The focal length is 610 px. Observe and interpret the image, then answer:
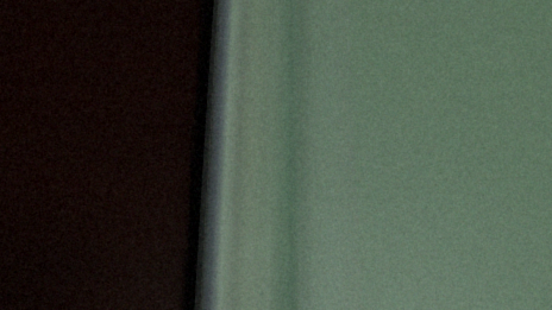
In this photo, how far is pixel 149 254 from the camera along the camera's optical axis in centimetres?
13.0

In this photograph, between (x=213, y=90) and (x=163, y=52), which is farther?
(x=163, y=52)

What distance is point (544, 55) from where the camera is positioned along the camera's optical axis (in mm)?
146

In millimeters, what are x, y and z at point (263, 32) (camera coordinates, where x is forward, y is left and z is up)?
(136, 3, 27)

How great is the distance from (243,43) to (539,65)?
70mm

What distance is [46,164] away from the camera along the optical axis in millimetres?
137

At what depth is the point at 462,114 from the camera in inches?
5.37

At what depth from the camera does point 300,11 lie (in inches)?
5.66

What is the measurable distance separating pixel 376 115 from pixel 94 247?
6.8 centimetres

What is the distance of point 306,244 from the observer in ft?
0.394

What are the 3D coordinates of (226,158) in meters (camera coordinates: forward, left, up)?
(0.122, 0.010, -0.001)

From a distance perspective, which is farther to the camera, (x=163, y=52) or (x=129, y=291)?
(x=163, y=52)

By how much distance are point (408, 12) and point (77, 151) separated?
0.277 feet

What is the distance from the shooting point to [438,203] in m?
0.127

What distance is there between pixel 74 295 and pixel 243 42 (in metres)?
0.065

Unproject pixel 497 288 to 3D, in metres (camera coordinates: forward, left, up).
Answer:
(0.120, -0.044, -0.026)

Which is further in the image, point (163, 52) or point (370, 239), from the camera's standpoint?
point (163, 52)

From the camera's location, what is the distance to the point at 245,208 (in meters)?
0.118

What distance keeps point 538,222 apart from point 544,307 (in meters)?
0.018

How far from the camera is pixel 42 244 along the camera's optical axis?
0.129 m
